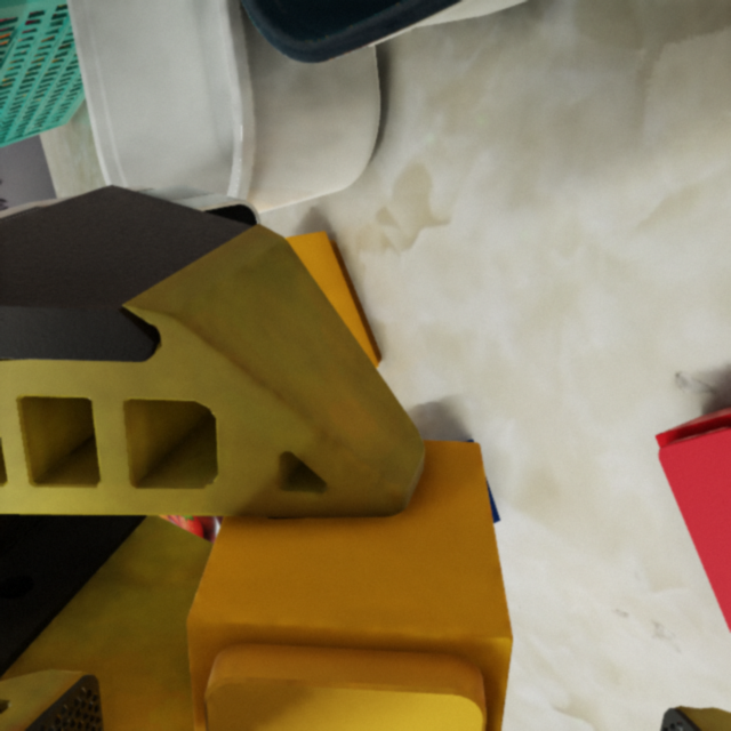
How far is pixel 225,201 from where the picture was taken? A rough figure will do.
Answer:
The depth is 18 cm.
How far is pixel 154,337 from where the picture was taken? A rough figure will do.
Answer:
The depth is 8 cm.
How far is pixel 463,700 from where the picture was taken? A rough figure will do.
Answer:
The depth is 8 cm.
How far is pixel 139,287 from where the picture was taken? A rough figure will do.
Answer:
The depth is 9 cm.
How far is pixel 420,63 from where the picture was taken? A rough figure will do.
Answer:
The depth is 28 cm.
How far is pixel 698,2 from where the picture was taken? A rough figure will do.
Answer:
The depth is 19 cm.
